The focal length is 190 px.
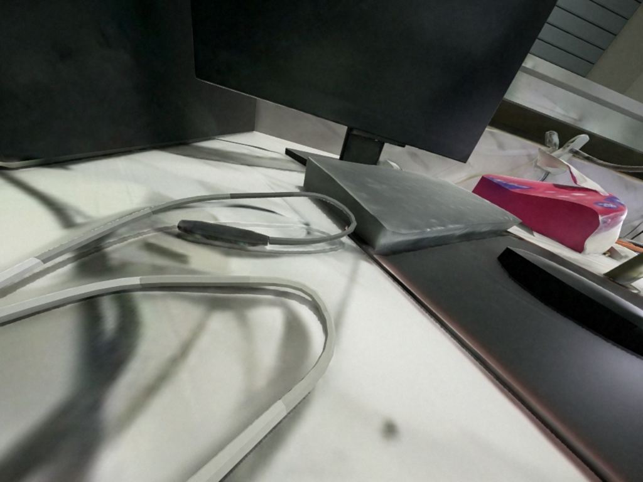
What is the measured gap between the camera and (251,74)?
180 millimetres

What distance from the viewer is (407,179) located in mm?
242

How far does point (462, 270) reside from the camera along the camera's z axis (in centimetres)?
14.1

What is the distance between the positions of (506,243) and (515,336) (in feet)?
0.589

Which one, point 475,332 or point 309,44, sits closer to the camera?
point 475,332

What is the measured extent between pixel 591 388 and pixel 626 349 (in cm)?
7.1

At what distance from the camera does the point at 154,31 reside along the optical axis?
16.2cm

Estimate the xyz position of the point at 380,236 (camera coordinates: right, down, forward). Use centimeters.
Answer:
(3.8, -0.3, 12.4)

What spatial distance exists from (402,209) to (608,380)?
12.7 cm

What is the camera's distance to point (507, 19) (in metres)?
0.257

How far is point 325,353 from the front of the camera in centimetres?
6.5

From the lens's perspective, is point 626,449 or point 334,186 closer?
point 626,449

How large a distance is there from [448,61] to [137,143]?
36.8 centimetres

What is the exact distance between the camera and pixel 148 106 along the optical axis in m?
0.173

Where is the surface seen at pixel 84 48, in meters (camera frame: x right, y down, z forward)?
(-0.147, -0.120, 0.121)

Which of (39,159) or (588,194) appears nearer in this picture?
(39,159)

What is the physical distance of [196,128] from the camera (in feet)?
0.799
